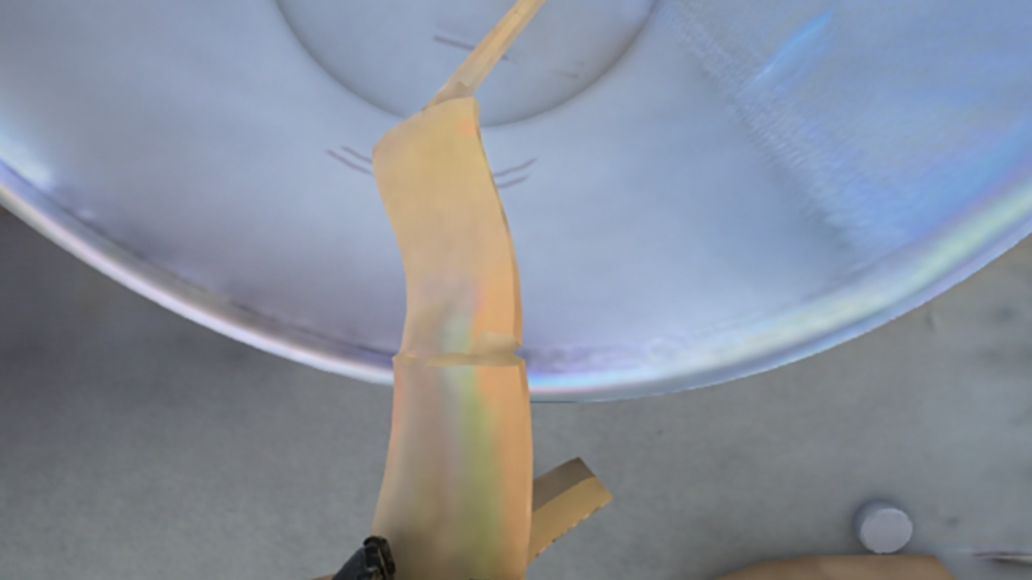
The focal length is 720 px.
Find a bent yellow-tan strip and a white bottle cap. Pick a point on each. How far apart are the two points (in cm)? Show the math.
Bent yellow-tan strip: at (445, 462), depth ≈ 7.6 cm
White bottle cap: at (878, 515), depth ≈ 52.8 cm
Gap across the image ≈ 36.6 cm
Depth gap = 52.8 - 7.6 = 45.2 cm
Straight-line distance = √(gap across the image² + depth gap²) = √(36.6² + 45.2²) = 58.2 cm
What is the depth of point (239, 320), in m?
0.138
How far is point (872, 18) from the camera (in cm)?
22.6
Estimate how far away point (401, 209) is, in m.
0.102
